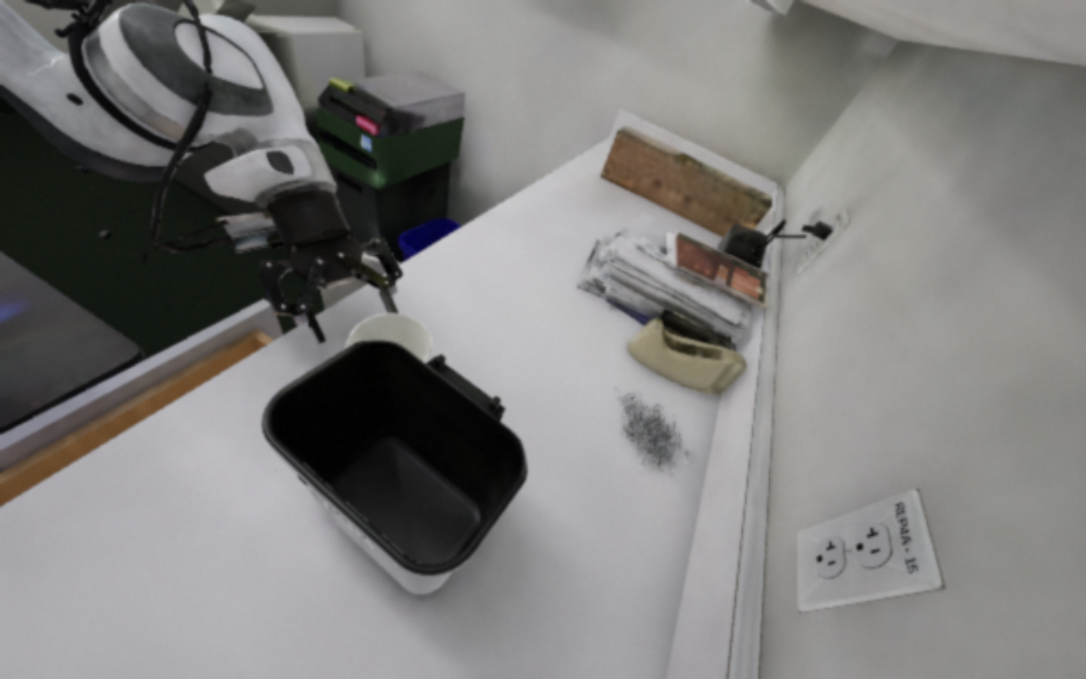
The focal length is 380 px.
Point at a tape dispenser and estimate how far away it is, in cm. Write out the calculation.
Position in the image: (722, 377)
Endpoints: (633, 336), (736, 380)
Span in pixels = √((736 - 633)² + (380 - 336)²) = 112 px
Actual span ≈ 18.4 cm
Distance = focal length × actual span / span in pixels = 380 × 18.4 / 112 = 62.4 cm
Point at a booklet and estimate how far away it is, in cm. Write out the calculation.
Position in the image: (745, 275)
Endpoints: (675, 248), (768, 292)
Span in pixels = √((768 - 675)² + (292 - 248)²) = 103 px
Actual span ≈ 19.9 cm
Distance = focal length × actual span / span in pixels = 380 × 19.9 / 103 = 73.4 cm
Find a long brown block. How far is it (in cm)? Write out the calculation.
Position in the image: (696, 204)
Endpoints: (611, 149), (758, 222)
Span in pixels = √((758 - 611)² + (222 - 149)²) = 164 px
Actual span ≈ 45.8 cm
Distance = focal length × actual span / span in pixels = 380 × 45.8 / 164 = 106.1 cm
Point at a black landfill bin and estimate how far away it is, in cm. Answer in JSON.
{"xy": [438, 459], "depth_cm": 43.2}
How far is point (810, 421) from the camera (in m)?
0.434
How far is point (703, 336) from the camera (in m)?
0.666
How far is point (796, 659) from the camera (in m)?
0.288
